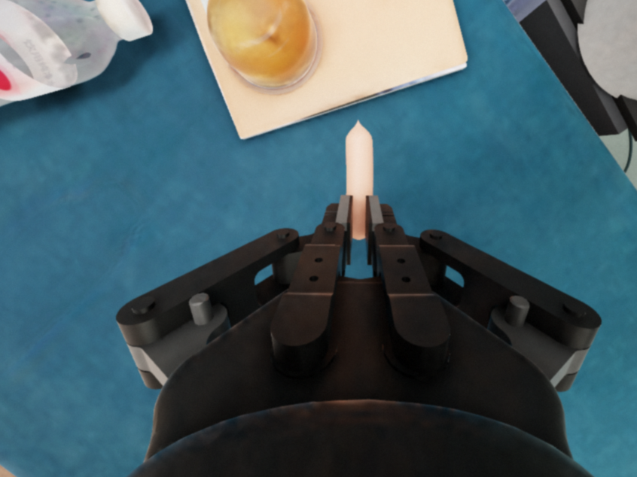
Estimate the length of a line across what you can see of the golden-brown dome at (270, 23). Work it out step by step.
Actual span ≈ 7.4 cm
Opposite edges: (222, 56), (307, 0)
Span in pixels = √((307 - 222)² + (56 - 0)²) = 102 px
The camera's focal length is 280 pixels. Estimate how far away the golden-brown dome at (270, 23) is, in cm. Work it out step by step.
Distance from the camera = focal length × actual span / span in pixels = 280 × 7.4 / 102 = 20.3 cm
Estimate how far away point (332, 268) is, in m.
0.08
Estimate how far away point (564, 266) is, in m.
0.29
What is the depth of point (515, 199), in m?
0.27
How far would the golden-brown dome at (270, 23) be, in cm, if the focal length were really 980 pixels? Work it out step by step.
Distance from the camera = focal length × actual span / span in pixels = 980 × 7.4 / 102 = 71.1 cm
